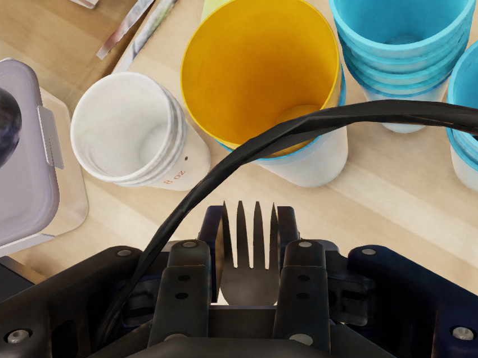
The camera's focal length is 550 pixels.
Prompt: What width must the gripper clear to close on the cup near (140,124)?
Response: Approximately 0.079 m

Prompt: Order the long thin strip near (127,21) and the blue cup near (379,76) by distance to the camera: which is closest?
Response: The blue cup

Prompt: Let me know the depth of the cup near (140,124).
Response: Approximately 0.459 m

